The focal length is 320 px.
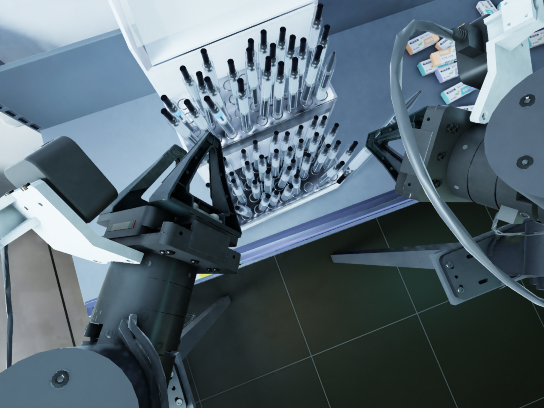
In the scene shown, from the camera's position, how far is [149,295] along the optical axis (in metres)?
0.191

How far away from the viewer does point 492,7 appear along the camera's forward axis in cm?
55.2

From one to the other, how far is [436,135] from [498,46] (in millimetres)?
71

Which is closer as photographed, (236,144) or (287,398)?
(236,144)

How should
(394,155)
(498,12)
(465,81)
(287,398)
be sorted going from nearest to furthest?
(498,12) < (465,81) < (394,155) < (287,398)

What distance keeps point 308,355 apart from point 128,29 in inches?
65.69

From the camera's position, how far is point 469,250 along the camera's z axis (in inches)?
5.74

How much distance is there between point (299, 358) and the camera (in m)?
1.643

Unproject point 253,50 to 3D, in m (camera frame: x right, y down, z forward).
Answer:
(-0.017, -0.139, 0.289)

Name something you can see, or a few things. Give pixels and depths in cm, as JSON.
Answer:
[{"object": "long strip", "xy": [356, 213], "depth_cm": 50.9}]

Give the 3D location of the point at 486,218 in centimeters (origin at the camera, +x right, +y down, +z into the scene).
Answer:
(118.9, 7.9, 177.8)

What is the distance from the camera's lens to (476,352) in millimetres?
1660

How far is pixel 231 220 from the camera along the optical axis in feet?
0.791

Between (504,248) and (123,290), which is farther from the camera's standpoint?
(504,248)

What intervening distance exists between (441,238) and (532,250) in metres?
1.511

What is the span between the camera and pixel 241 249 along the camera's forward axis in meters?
0.493

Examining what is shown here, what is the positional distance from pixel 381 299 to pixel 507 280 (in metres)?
1.691

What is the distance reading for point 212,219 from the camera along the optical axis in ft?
0.703
